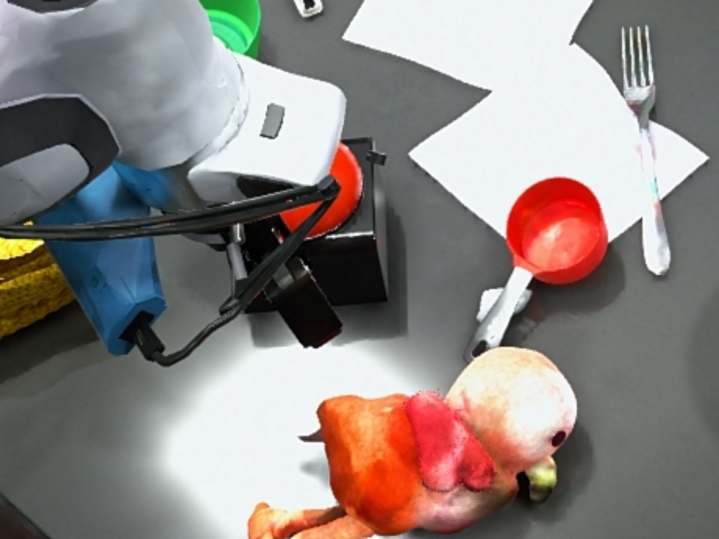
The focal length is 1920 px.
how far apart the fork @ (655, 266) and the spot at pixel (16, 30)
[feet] 1.9 feet.
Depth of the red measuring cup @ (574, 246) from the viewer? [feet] 4.5 feet.
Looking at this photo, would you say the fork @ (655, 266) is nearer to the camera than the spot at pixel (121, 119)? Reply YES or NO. NO.
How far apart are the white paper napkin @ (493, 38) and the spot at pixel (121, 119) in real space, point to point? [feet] 1.9 feet.
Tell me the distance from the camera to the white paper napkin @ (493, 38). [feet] 4.9 feet.
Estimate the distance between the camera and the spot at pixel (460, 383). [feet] 4.1 feet.
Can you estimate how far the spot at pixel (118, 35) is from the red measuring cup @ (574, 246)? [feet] 1.7 feet.
